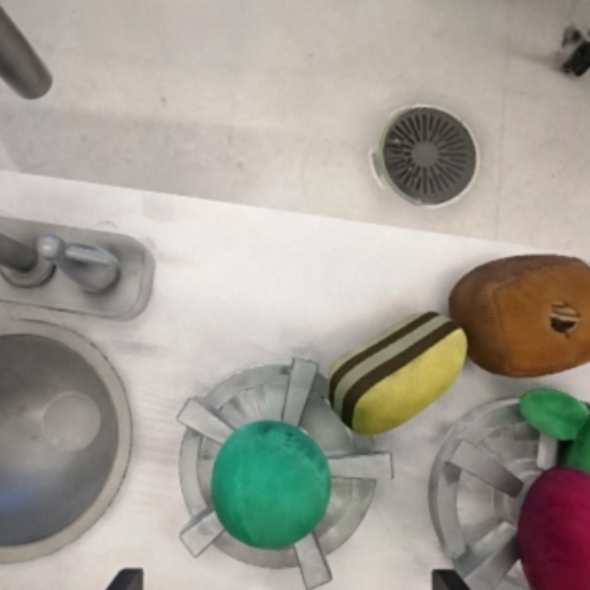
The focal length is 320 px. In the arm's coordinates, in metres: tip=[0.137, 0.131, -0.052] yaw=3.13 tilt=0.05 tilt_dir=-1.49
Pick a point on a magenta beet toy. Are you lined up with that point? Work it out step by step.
Magenta beet toy: at (563, 542)
Where the gripper would land: (287, 519)
Offset right in the picture ≈ 0.135 m
Offset up in the picture ≈ -0.017 m
Picture right, in the arm's axes = (cos(yaw), sin(yaw)) = (cos(3.13), sin(3.13)) = (-1.000, 0.012)
Picture up, in the arm's axes = (-sin(yaw), cos(yaw)) = (-0.012, -1.000)
Move = offset right · picture right + offset up · picture up = 0.135 · (-1.000, 0.012) + (-0.017) · (-0.012, -1.000) = (-0.135, 0.019) m
Target = tip + move = (0.137, 0.131) + (-0.135, 0.019) = (0.002, 0.150) m
Distance to move = √((-0.135)² + 0.019²) = 0.136 m
Lined up (within 0.02 m)? 0.136 ≥ 0.02, so no
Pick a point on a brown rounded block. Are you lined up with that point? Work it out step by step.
Brown rounded block: at (512, 335)
Where the gripper would land: (287, 519)
Offset right in the picture ≈ 0.123 m
Offset up in the picture ≈ 0.085 m
Picture right, in the arm's axes = (cos(yaw), sin(yaw)) = (cos(3.13), sin(3.13)) = (-1.000, 0.012)
Picture up, in the arm's axes = (-sin(yaw), cos(yaw)) = (-0.012, -1.000)
Move = offset right · picture right + offset up · picture up = 0.123 · (-1.000, 0.012) + 0.085 · (-0.012, -1.000) = (-0.124, -0.084) m
Target = tip + move = (0.137, 0.131) + (-0.124, -0.084) = (0.013, 0.047) m
Distance to move = √((-0.124)² + (-0.084)²) = 0.150 m
Lined up (within 0.02 m)? 0.150 ≥ 0.02, so no
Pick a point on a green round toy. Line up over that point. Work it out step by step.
Green round toy: at (269, 468)
Where the gripper would land: (287, 519)
Offset right in the picture ≈ -0.009 m
Offset up in the picture ≈ 0.021 m
Picture right, in the arm's axes = (cos(yaw), sin(yaw)) = (cos(3.13), sin(3.13)) = (-1.000, 0.012)
Picture up, in the arm's axes = (-sin(yaw), cos(yaw)) = (-0.012, -1.000)
Move = offset right · picture right + offset up · picture up = -0.009 · (-1.000, 0.012) + 0.021 · (-0.012, -1.000) = (0.009, -0.021) m
Target = tip + move = (0.137, 0.131) + (0.009, -0.021) = (0.146, 0.110) m
Distance to move = √(0.009² + (-0.021)²) = 0.023 m
Lined up before moving (within 0.02 m)? 0.023 ≥ 0.02, so no
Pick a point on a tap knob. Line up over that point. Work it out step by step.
Tap knob: at (100, 277)
Where the gripper would land: (287, 519)
Offset right in the picture ≈ -0.116 m
Offset up in the picture ≈ 0.123 m
Picture right, in the arm's axes = (cos(yaw), sin(yaw)) = (cos(3.13), sin(3.13)) = (-1.000, 0.012)
Picture up, in the arm's axes = (-sin(yaw), cos(yaw)) = (-0.012, -1.000)
Move = offset right · picture right + offset up · picture up = -0.116 · (-1.000, 0.012) + 0.123 · (-0.012, -1.000) = (0.115, -0.124) m
Target = tip + move = (0.137, 0.131) + (0.115, -0.124) = (0.252, 0.007) m
Distance to move = √(0.115² + (-0.124)²) = 0.169 m
Lined up before moving (within 0.02 m)? 0.169 ≥ 0.02, so no
